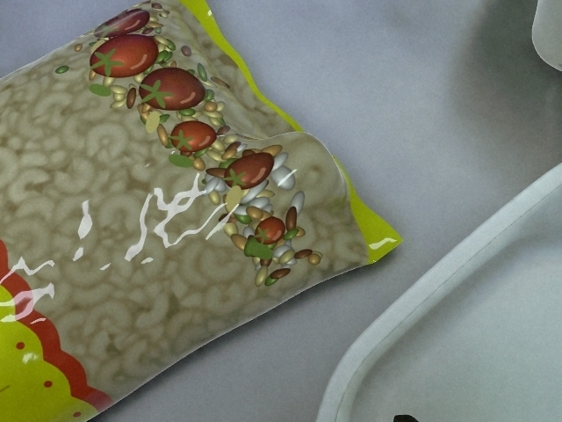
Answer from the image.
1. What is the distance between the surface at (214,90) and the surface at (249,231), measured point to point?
Estimated: 6 centimeters.
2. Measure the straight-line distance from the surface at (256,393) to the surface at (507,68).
That's roughly 17 centimeters.
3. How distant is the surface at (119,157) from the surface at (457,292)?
I'd say 13 centimeters.
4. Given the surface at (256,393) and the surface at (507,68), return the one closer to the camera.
Should be the surface at (256,393).
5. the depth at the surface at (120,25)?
Maybe 23 centimeters.
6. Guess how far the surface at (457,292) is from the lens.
That's 22 centimeters.
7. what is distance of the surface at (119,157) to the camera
20 centimeters from the camera.
